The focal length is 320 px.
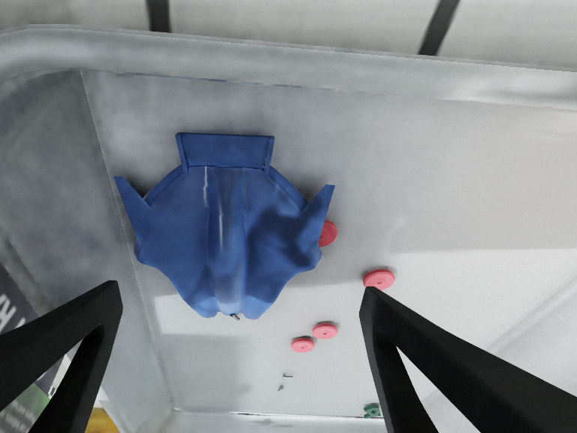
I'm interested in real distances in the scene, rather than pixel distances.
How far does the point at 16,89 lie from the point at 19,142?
0.056 feet

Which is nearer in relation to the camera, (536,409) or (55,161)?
(536,409)

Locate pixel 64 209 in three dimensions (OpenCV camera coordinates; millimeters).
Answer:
(-67, -2, 88)

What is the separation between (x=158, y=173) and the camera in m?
0.10

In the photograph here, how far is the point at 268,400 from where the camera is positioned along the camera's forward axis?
0.833ft

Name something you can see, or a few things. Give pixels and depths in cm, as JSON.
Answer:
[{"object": "blue body shell", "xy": [267, 228], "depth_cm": 11.4}]

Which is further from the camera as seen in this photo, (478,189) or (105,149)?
(478,189)

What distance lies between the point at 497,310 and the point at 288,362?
12.1cm

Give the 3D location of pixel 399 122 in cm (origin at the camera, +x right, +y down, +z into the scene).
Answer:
(3.2, -2.8, 10.0)

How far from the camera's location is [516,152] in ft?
0.37

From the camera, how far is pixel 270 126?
0.10 metres

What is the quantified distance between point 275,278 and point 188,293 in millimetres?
40

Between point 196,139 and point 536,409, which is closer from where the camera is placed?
point 536,409

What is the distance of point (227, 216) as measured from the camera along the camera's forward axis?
105mm

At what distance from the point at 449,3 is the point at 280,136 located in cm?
5.2

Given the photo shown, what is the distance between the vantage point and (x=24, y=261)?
0.08 meters

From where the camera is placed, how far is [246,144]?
0.317 feet

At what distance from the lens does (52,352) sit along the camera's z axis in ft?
0.23
